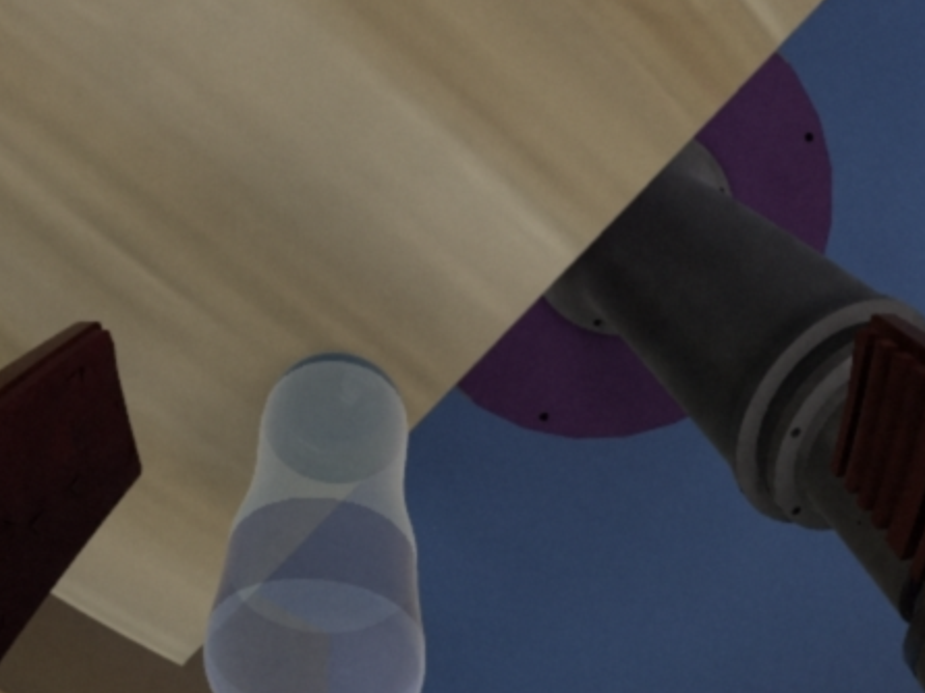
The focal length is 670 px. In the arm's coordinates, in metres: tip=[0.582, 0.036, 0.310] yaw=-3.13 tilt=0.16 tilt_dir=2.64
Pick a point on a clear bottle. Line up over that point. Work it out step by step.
Clear bottle: pixel (332, 499)
Where the gripper would land: (416, 142)
Offset right in the image ≈ -0.036 m
Offset up in the image ≈ -0.091 m
Image right, in the arm's axes = (cos(yaw), sin(yaw)) = (cos(-3.13), sin(-3.13)) = (-1.000, -0.012)
Image up, in the arm's axes = (-sin(yaw), cos(yaw)) = (0.012, -1.000)
Move = offset right * image right + offset up * image up = -0.036 * (-1.000, -0.012) + (-0.091) * (0.012, -1.000) = (0.035, 0.091) m
Goal = tip + move = (0.582, 0.036) + (0.035, 0.091) = (0.617, 0.127) m
Length of the move = sqrt(0.035^2 + 0.091^2) = 0.097 m
Lined up before moving (within 0.02 m)? 0.097 >= 0.02, so no
